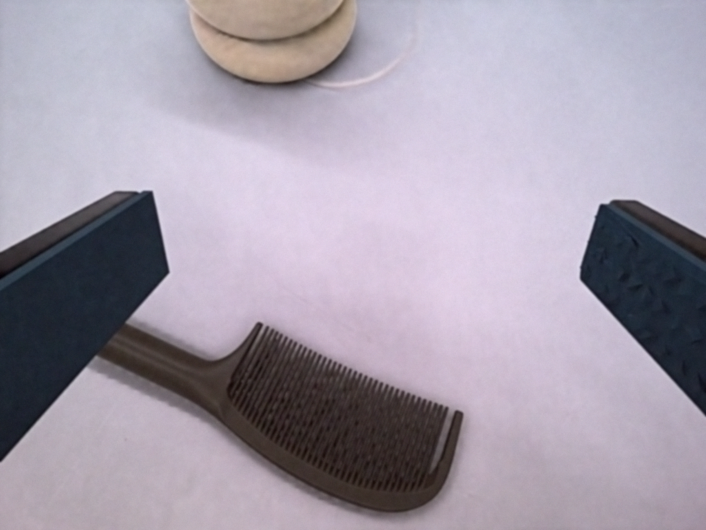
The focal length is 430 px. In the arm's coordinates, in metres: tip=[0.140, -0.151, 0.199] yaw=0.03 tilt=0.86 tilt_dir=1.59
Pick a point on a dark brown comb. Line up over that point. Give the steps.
Dark brown comb: at (320, 475)
Where the gripper would land: (361, 347)
Error right in the picture ≈ -0.016 m
Error up in the picture ≈ -0.056 m
Picture right, in the arm's axes = (cos(yaw), sin(yaw)) = (cos(0.03), sin(0.03)) = (1.000, 0.030)
Picture up, in the arm's axes = (-sin(yaw), cos(yaw)) = (-0.030, 1.000)
Move = error right × picture right + error up × picture up = -0.016 × (1.000, 0.030) + (-0.056) × (-0.030, 1.000) = (-0.014, -0.056) m
New position = tip + move = (0.140, -0.151) + (-0.014, -0.056) = (0.126, -0.207) m
Distance to move = √((-0.014)² + (-0.056)²) = 0.058 m
Already lined up (within 0.02 m)? 0.058 ≥ 0.02, so no
